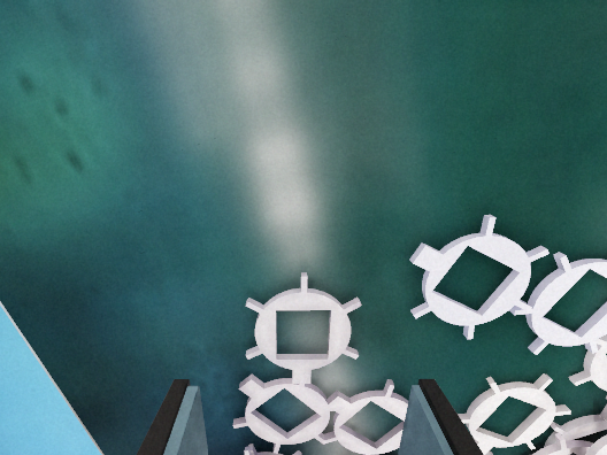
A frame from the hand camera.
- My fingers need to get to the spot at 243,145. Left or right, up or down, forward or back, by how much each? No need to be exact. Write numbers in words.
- left: one inch, up: three inches, forward: one inch
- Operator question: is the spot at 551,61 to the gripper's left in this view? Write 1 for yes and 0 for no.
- 0
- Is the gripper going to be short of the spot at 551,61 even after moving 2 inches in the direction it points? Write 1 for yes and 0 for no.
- 0
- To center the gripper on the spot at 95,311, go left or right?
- left
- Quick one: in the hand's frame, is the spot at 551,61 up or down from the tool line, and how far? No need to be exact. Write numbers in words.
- up: four inches
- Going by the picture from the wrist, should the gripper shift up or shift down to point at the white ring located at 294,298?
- up
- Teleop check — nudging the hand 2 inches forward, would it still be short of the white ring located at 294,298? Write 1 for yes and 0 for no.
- 0
